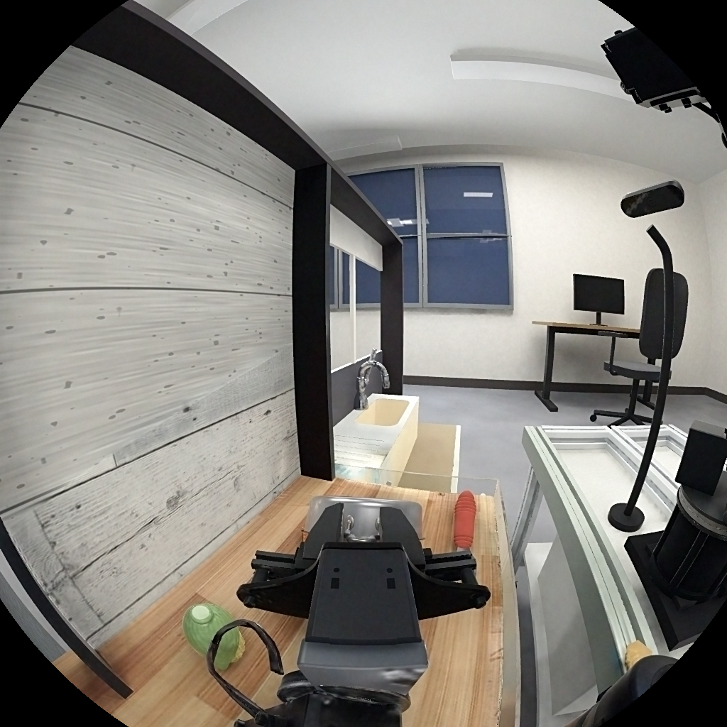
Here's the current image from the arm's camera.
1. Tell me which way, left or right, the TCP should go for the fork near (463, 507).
right
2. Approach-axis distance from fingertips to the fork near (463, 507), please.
about 110mm
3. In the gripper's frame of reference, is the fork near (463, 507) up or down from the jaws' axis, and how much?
71mm down
